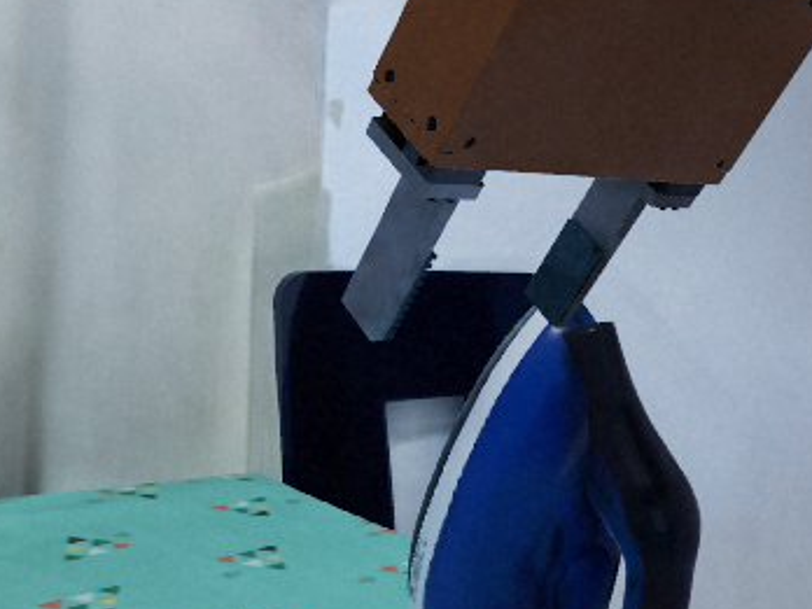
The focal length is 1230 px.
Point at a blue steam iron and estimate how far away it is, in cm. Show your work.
Pixel: (598, 481)
Edges: (424, 496), (699, 511)
Apparent span = sqrt((699 - 424)^2 + (511 - 496)^2) = 275 px
True span: about 13.3 cm
Depth = focal length * true span / apparent span = 1230 * 13.3 / 275 = 59.5 cm
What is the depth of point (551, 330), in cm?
60.2
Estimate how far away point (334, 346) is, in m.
1.374
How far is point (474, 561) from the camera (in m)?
0.588
